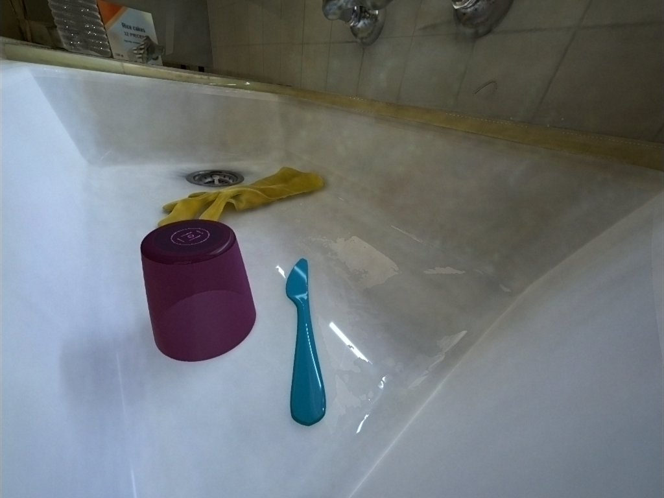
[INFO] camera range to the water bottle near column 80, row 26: 439 millimeters
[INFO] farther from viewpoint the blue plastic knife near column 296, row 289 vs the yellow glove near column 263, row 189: the yellow glove
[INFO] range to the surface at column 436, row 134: 381 millimeters
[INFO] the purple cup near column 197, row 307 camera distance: 159 millimeters
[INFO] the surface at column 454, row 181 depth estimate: 359 millimeters
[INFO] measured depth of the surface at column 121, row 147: 502 millimeters
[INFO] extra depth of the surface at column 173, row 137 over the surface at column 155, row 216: 199 millimeters
